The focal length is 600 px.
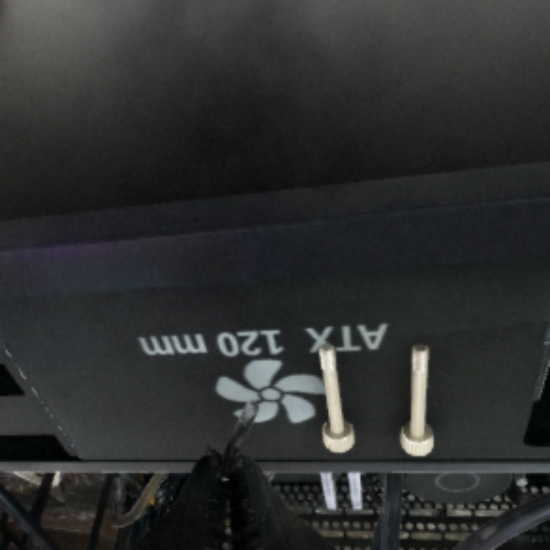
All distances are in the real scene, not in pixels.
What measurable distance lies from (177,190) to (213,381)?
5.4 centimetres

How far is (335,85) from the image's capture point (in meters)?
0.142

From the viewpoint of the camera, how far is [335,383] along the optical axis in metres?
0.141

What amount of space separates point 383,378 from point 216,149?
66 mm

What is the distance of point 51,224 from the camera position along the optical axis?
11.6 centimetres

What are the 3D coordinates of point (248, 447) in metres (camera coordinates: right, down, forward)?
(-0.008, 0.050, 0.170)

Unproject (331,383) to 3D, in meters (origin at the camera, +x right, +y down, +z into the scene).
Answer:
(0.013, 0.026, 0.141)

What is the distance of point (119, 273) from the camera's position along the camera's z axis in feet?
0.377

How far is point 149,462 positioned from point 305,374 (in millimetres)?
66

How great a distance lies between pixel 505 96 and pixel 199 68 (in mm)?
77

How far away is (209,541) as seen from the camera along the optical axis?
0.095 meters

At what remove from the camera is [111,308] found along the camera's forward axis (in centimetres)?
13.2

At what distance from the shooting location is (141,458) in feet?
0.586

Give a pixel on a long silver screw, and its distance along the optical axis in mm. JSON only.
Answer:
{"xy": [415, 436], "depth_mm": 152}

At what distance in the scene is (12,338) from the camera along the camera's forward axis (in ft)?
0.464
